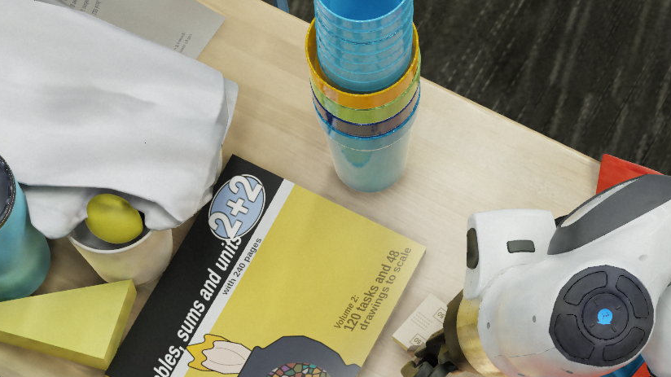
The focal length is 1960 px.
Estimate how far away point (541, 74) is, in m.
2.85
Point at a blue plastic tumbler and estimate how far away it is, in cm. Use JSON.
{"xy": [381, 172], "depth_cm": 167.1}
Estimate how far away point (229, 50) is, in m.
1.78
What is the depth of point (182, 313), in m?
1.69
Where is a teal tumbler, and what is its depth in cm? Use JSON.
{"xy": [2, 257], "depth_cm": 159.9}
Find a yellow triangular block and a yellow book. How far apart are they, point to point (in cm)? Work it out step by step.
Yellow triangular block: pixel (48, 323), depth ≈ 166.7 cm
Yellow book: pixel (278, 375), depth ≈ 166.4 cm
Offset in the image plane ≈ 20.1 cm
Depth offset = 166.7 − 166.4 = 0.3 cm
Straight-line distance = √(offset in the image plane² + depth offset²) = √(20.1² + 0.3²) = 20.1 cm
